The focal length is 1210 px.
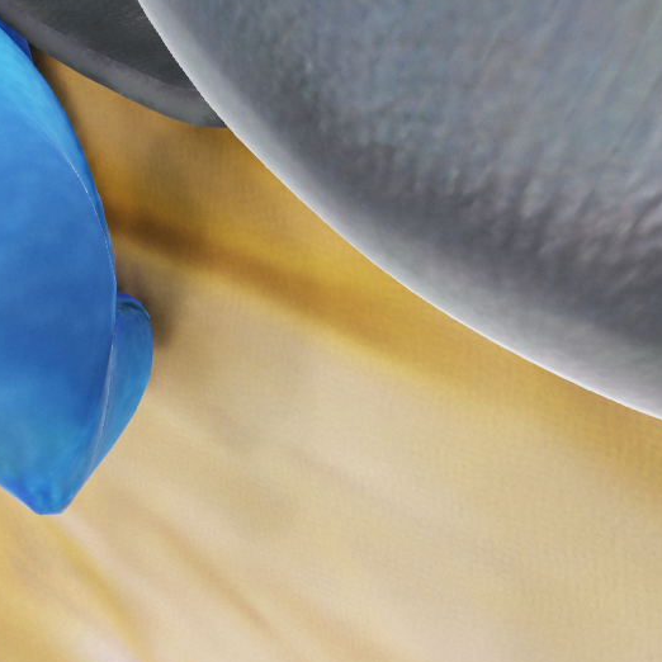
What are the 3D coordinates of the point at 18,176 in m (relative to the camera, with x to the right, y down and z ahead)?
(-0.053, -0.026, 0.205)

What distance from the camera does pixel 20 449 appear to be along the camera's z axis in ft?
0.763

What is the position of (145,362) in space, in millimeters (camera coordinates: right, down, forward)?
(-43, 7, 279)

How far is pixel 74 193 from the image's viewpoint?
20.3 cm

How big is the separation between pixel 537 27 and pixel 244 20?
38mm

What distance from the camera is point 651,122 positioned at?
0.281 ft

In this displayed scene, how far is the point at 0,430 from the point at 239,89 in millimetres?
128

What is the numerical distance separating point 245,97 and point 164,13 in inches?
0.65

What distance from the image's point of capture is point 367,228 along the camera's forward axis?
0.121m

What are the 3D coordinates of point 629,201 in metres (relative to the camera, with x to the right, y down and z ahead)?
(0.023, -0.010, 0.092)

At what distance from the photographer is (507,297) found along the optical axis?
4.34 inches

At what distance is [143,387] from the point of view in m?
0.284

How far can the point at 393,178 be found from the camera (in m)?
0.110

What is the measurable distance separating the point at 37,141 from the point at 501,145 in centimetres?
12.1

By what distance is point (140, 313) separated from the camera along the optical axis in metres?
0.275

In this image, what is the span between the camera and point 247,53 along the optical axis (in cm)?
11.9
